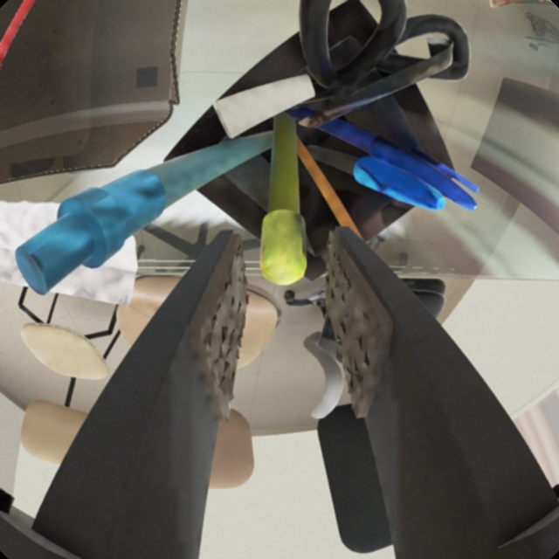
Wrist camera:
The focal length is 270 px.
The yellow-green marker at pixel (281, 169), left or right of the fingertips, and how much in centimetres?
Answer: Maybe 0.1 centimeters left.
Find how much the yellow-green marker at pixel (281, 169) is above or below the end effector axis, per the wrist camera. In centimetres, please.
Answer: Nudge it 2.7 centimeters up.
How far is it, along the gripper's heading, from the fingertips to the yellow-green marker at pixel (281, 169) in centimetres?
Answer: About 2.9 centimeters, forward only.
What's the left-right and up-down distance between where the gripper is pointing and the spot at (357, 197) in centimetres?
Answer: Move 3.2 centimeters right and 1.6 centimeters up.
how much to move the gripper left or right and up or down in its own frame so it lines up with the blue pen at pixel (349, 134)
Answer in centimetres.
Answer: In the end effector's frame, pointing the fingers straight at the blue pen at pixel (349, 134) calls for a shift of 2.7 centimeters right and 4.3 centimeters up.
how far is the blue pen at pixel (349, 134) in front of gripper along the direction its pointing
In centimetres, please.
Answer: Approx. 3.8 centimeters.
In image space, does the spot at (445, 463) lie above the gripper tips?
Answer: No.
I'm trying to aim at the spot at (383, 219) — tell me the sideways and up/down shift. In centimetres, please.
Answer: Move 3.9 centimeters right and 1.0 centimeters up to align with the spot at (383, 219).
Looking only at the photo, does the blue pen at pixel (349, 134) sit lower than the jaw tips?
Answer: No.
